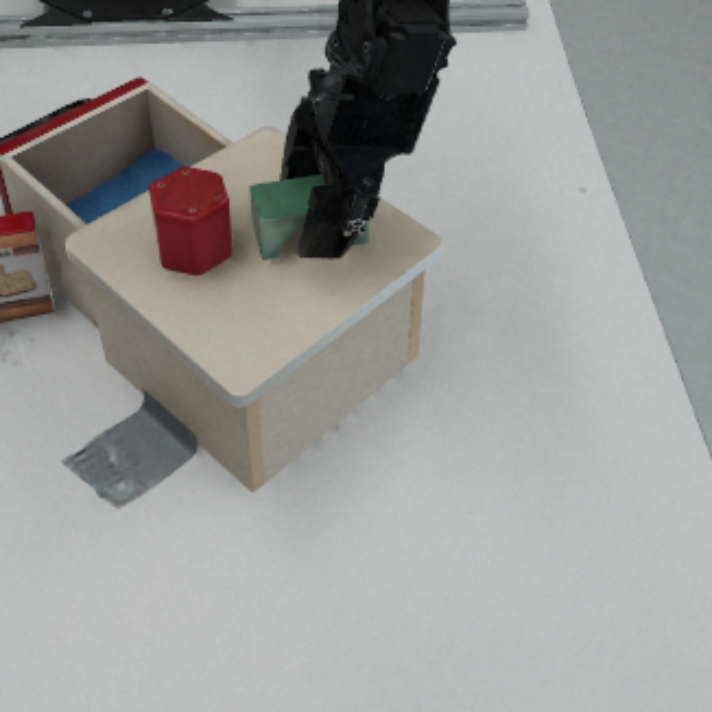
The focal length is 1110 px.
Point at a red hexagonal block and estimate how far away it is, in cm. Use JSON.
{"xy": [206, 241], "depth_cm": 57.1}
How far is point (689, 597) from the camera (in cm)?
57.8
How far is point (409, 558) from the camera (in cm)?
58.6
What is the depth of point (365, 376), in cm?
64.4
